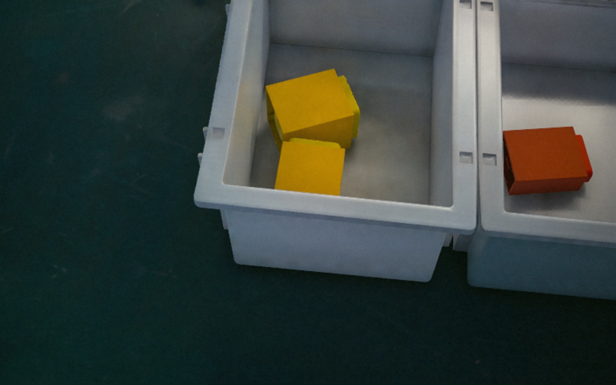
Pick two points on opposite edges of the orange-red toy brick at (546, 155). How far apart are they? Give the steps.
True size: about 3.5 cm
Edge pixels: (545, 128), (549, 192)
Size in the image = sqrt((549 - 545)^2 + (192 - 128)^2) = 64 px
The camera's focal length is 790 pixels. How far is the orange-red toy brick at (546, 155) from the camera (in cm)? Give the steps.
Distance = focal length * true size / size in the image = 790 * 3.5 / 64 = 43.2 cm
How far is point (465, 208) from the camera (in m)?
0.330
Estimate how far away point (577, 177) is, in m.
0.408
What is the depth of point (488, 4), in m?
0.388
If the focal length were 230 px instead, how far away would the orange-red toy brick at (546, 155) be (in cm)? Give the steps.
Distance = focal length * true size / size in the image = 230 * 3.5 / 64 = 12.6 cm
